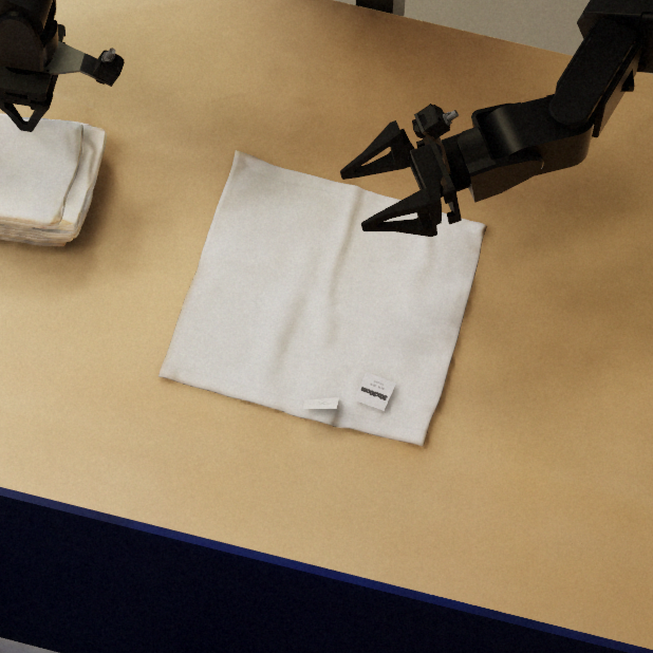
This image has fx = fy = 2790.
The camera is separated from the spot at pixel [445, 119] by 9 ft.
Measured from the camera, the folded towel at pixel [19, 182] is 10 ft away.
In camera coordinates, the white towel at pixel [394, 312] has a depth of 10 ft.
From the viewpoint of this photo, the spot at pixel [145, 220] is 10 ft away.
From the lens, the spot at pixel [302, 98] is about 11 ft away.
The camera's distance to the spot at pixel [204, 147] comes out to 10 ft.
